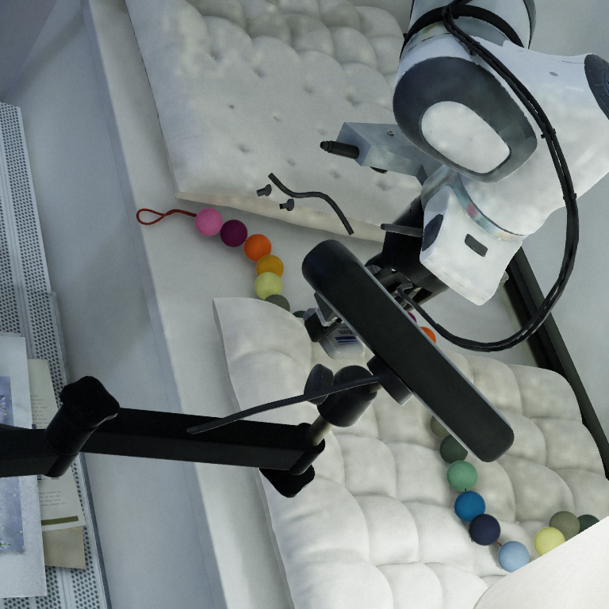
**Work out how far the spot at pixel [275, 196] is from the camera's viewpoint.**
159.2 cm

**Identify the one closer to the camera: the spot at pixel [448, 262] or the colourful ball garland at [451, 452].**
the spot at pixel [448, 262]

**What's the depth of the spot at pixel [579, 130] in this frame?**
112.4 cm

**distance camera the spot at pixel [412, 350]**
86.9 cm

